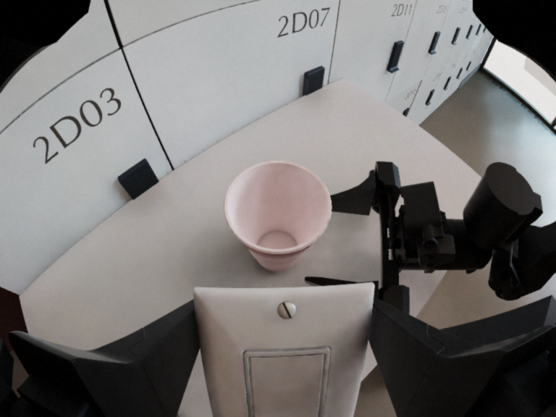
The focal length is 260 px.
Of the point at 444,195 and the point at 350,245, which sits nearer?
the point at 350,245

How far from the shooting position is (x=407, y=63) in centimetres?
73.2

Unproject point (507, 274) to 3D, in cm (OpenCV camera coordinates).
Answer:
(22.3, 6.4, 17.2)

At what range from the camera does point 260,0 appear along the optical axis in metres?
0.271

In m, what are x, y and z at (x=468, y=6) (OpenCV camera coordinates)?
(0.972, -1.032, 0.754)

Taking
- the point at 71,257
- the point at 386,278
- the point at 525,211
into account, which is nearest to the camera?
the point at 525,211

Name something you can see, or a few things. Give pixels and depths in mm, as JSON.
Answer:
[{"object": "cup", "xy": [299, 202], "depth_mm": 276}]

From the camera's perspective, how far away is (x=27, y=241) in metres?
0.244

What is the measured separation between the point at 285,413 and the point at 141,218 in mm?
334

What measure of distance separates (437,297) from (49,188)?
1.364 metres

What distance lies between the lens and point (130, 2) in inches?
6.76

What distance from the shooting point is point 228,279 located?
0.985ft

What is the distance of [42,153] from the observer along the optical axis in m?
0.205

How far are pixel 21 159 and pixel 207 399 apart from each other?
0.350 m

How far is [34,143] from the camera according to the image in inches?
7.49

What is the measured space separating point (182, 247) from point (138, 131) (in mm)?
169

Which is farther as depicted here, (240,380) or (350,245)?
(350,245)

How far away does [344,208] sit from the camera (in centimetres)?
29.5
